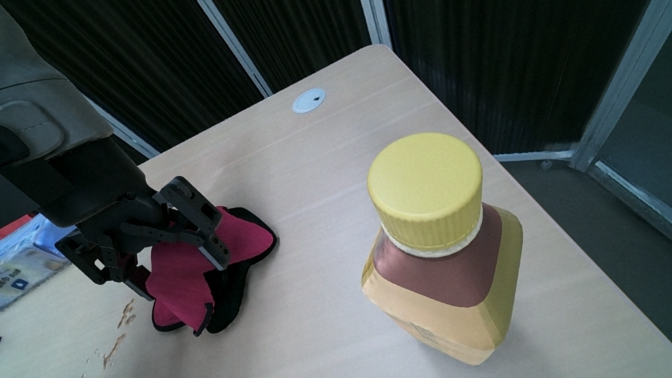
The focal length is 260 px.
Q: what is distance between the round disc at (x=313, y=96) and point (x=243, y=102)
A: about 57.4 cm
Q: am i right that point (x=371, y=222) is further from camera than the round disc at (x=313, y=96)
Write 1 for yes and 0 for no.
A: 0
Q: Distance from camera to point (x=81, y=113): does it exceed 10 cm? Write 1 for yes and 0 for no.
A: 1
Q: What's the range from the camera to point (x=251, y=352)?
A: about 27.9 cm
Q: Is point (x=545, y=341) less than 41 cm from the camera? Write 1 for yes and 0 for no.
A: 1
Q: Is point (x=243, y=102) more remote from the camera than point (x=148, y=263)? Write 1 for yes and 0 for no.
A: 1
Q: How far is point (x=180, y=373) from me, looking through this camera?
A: about 29.6 cm
